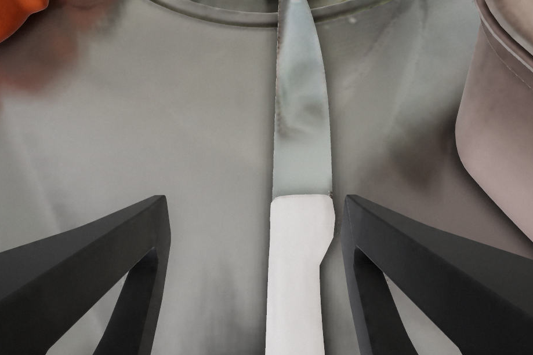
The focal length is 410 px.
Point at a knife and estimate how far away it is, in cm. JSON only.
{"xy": [301, 348], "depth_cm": 13.2}
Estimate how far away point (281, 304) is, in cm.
13.7
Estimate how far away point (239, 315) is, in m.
0.150
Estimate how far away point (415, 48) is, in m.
0.186
